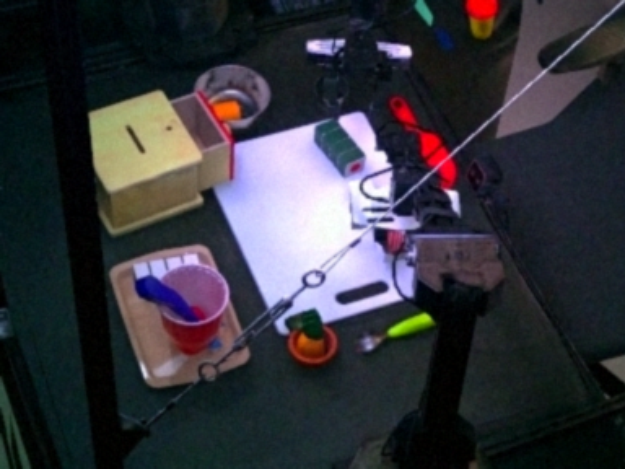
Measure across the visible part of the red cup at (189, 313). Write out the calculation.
True size ≈ 13.0 cm
Endpoints: (184, 355), (197, 263)
Apparent size = sqrt((197 - 184)^2 + (355 - 263)^2) = 93 px
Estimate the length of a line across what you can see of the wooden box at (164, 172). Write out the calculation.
True size ≈ 18.4 cm
Endpoints: (140, 96), (178, 214)
Apparent size = sqrt((178 - 140)^2 + (214 - 96)^2) = 124 px
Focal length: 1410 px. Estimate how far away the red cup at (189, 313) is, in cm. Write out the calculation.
Distance from the camera = focal length * true size / apparent size = 1410 * 13.0 / 93 = 197.1 cm
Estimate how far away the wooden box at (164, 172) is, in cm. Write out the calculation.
Distance from the camera = focal length * true size / apparent size = 1410 * 18.4 / 124 = 209.2 cm
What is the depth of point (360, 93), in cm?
229.9
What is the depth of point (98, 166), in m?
2.002
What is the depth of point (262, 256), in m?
2.066
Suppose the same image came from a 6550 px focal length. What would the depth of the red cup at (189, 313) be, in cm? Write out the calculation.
Distance from the camera = focal length * true size / apparent size = 6550 * 13.0 / 93 = 915.6 cm
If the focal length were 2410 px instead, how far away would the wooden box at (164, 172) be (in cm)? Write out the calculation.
Distance from the camera = focal length * true size / apparent size = 2410 * 18.4 / 124 = 357.6 cm
